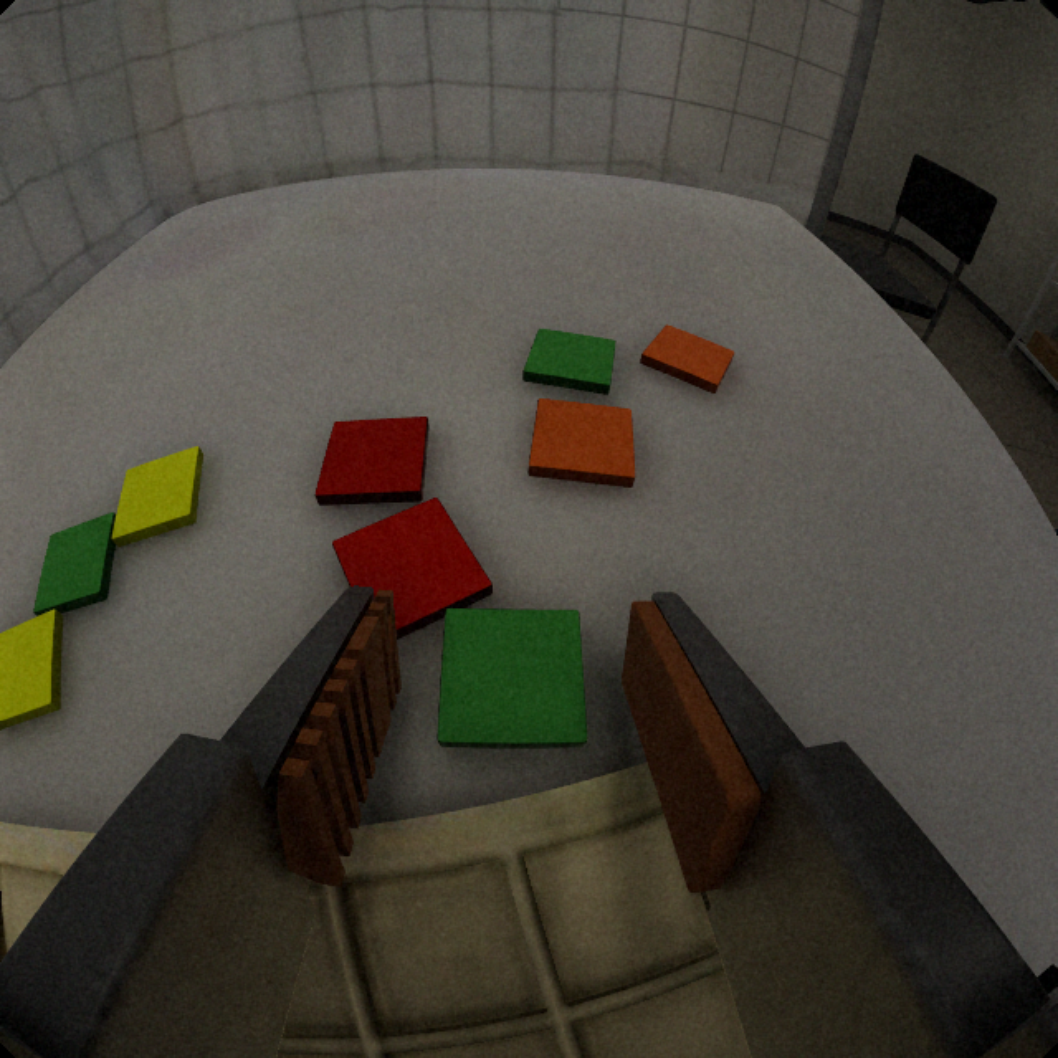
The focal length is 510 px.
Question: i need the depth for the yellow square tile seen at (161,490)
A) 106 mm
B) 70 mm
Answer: A)

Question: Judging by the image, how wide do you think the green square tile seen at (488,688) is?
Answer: 25 mm.

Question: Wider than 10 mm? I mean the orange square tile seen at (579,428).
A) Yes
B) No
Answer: A)

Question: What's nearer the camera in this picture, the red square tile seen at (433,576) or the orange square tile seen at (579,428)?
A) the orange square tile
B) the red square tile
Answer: B)

